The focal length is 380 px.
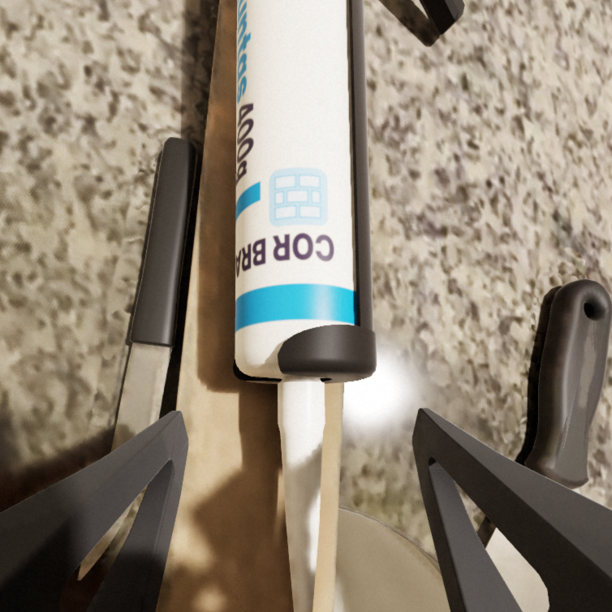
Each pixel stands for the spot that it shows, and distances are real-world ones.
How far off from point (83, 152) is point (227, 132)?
0.070 metres

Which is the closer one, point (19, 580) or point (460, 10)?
point (19, 580)

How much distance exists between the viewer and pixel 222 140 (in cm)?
18.4

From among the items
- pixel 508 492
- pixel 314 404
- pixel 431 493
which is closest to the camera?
pixel 508 492

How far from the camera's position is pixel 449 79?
256 millimetres

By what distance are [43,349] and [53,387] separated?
1.7 cm

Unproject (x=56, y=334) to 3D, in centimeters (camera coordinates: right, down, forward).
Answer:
(-11.1, 1.6, 16.2)

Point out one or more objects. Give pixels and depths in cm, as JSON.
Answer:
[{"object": "black handled putty knife", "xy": [580, 346], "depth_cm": 20.6}, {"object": "white sealant nozzle", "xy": [300, 502], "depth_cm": 11.5}]

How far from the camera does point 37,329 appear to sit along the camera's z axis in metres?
0.161

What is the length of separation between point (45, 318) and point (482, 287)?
0.727ft

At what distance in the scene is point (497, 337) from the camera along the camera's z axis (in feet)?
0.703

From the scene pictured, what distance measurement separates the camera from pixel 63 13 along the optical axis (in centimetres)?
20.9

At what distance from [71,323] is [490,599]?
18.2cm

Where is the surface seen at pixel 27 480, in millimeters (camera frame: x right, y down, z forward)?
(-117, 75, 141)

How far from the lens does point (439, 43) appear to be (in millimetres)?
262

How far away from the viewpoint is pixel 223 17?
0.203 meters

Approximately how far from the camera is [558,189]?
0.832 feet

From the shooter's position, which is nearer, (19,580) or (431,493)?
(19,580)
